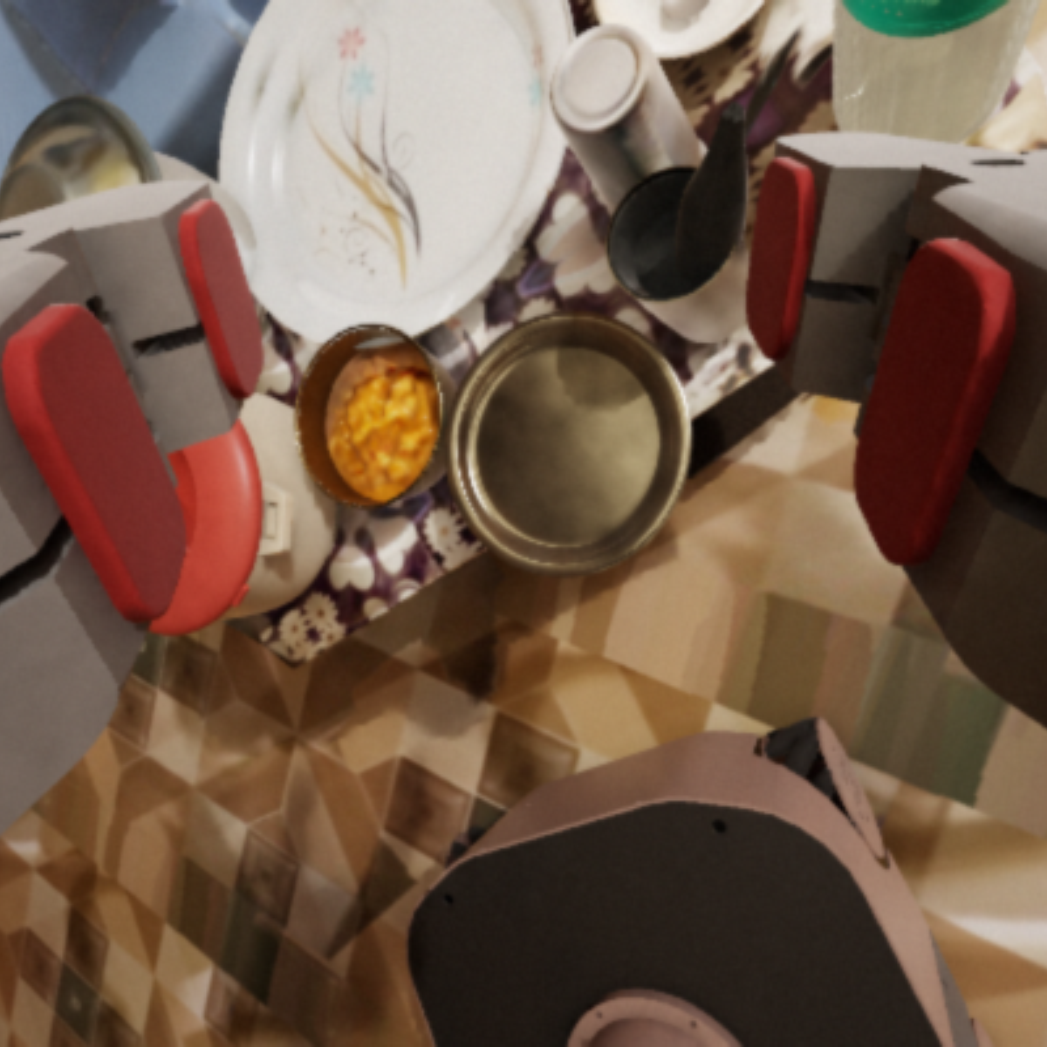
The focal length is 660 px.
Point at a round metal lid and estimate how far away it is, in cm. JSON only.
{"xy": [548, 496], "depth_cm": 38.6}
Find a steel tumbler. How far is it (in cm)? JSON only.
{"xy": [726, 302], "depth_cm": 31.9}
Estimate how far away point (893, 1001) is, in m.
0.515
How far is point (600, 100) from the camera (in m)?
0.300
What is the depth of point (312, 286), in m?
0.506
